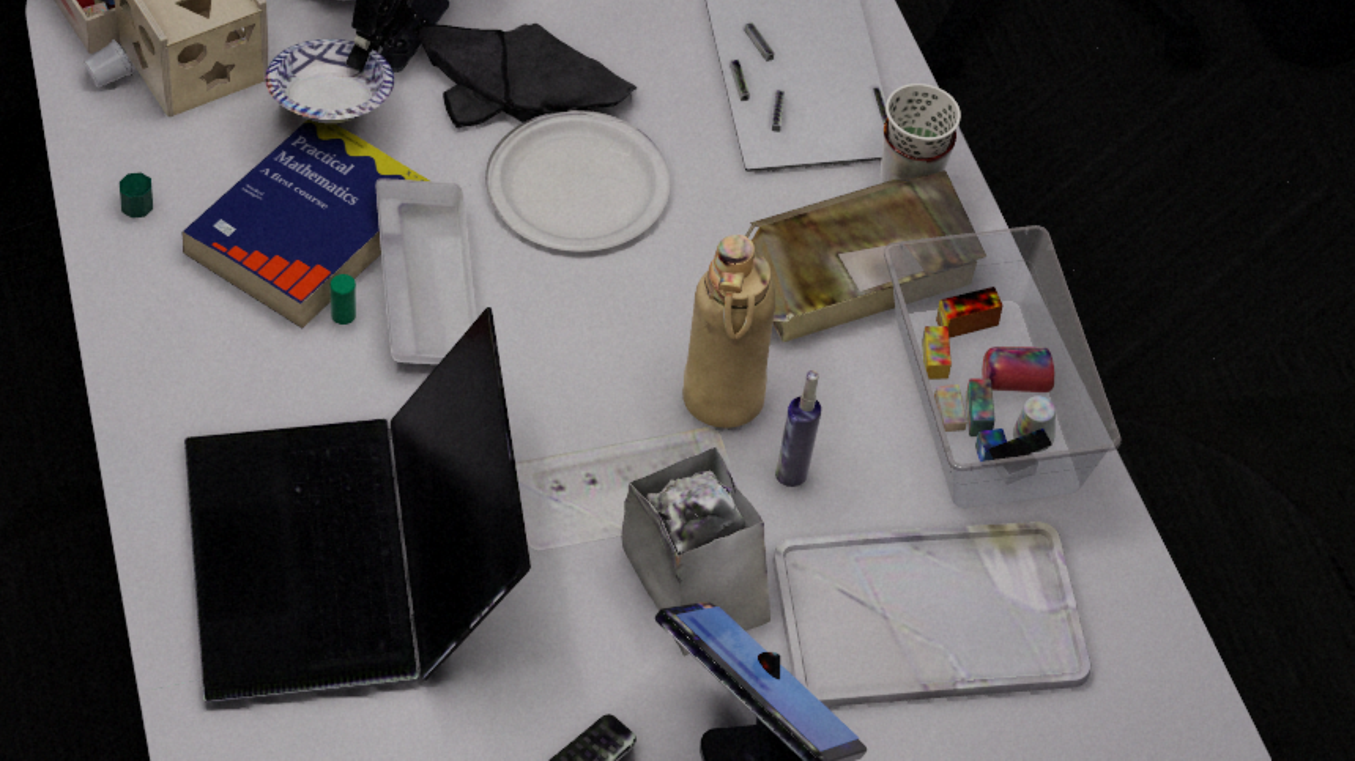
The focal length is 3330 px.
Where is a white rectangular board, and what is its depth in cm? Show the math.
Position in the image: (821, 57)
Endpoints: (725, 82), (877, 69)
Size in the image = √((877 - 725)² + (82 - 69)²) = 153 px
Real size ≈ 19.6 cm
Depth = focal length × real size / size in the image = 3330 × 19.6 / 153 = 426.6 cm
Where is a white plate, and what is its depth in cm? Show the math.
Position in the image: (594, 200)
Endpoints: (485, 181), (669, 181)
Size in the image = 669 - 485 = 184 px
Real size ≈ 22.3 cm
Depth = focal length × real size / size in the image = 3330 × 22.3 / 184 = 403.6 cm
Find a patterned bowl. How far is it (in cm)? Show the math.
Position in the image: (323, 77)
Endpoints: (266, 81), (393, 81)
Size in the image = 393 - 266 = 127 px
Real size ≈ 15.0 cm
Depth = focal length × real size / size in the image = 3330 × 15.0 / 127 = 393.3 cm
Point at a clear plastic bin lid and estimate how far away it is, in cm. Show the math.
Position in the image: (1024, 615)
Endpoints: (783, 624), (1076, 601)
Size in the image = √((1076 - 783)² + (624 - 601)²) = 294 px
Real size ≈ 33.0 cm
Depth = focal length × real size / size in the image = 3330 × 33.0 / 294 = 373.8 cm
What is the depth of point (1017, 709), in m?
3.618
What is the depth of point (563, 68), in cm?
412.9
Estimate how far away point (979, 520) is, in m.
3.776
